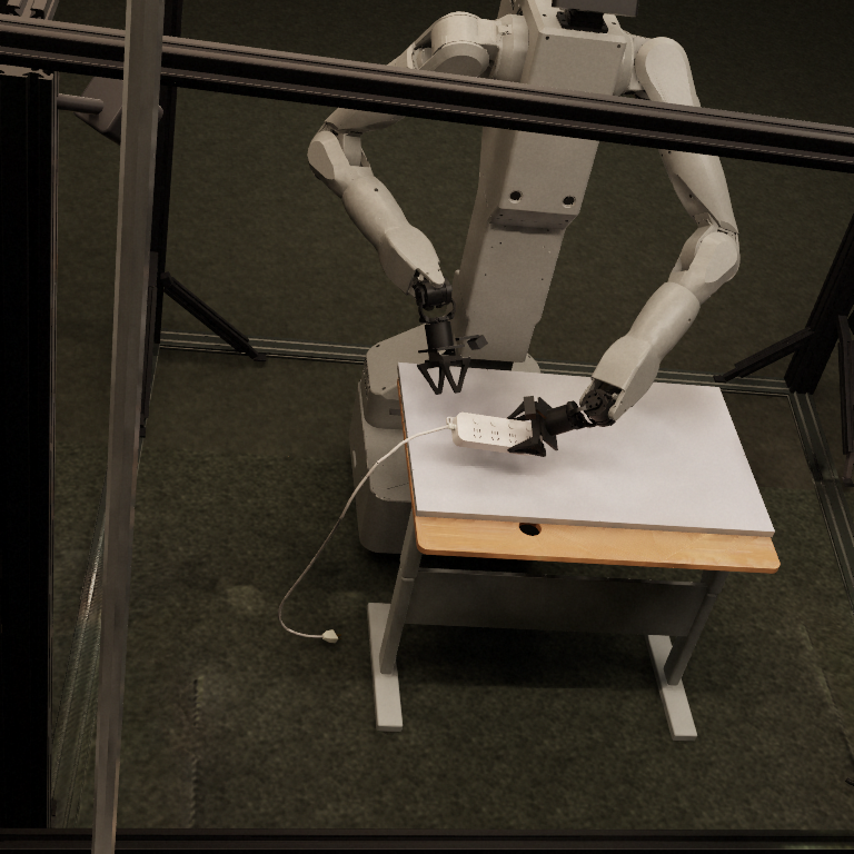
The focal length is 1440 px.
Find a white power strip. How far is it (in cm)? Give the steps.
Pixel: (462, 424)
Endpoints: (486, 450), (490, 415)
Size in the image = sqrt((490 - 486)**2 + (450 - 415)**2) = 35 px
Real size ~ 7.6 cm
Depth = focal length * real size / size in the image = 1440 * 7.6 / 35 = 312.7 cm
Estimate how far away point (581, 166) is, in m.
3.09
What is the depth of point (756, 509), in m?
3.22
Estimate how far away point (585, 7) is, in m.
2.81
